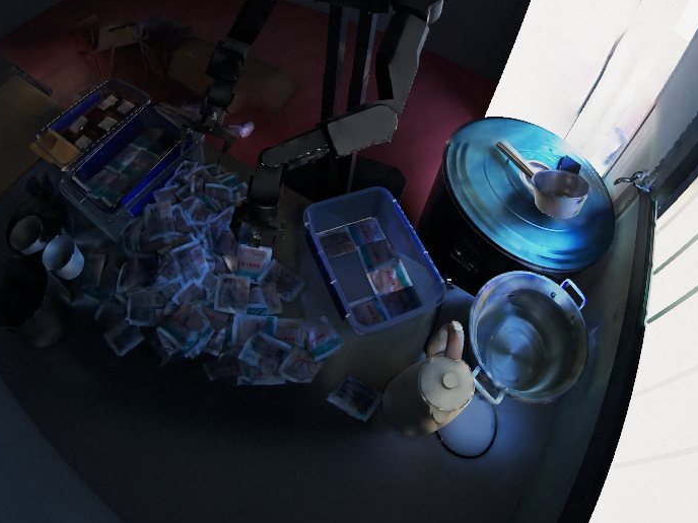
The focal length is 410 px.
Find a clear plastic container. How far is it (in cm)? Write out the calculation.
Pixel: (353, 208)
Edges: (322, 278), (417, 236)
Size in pixels = √((417 - 322)² + (278 - 236)²) = 104 px
Actual size ≈ 25.7 cm
Depth = focal length · actual size / size in pixels = 410 · 25.7 / 104 = 101.3 cm
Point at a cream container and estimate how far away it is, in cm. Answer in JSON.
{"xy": [445, 378], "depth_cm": 66.8}
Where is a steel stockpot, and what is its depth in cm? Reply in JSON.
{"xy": [536, 360], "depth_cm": 93.6}
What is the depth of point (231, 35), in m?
1.17
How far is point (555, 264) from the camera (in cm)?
102.1
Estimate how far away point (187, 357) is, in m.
0.89
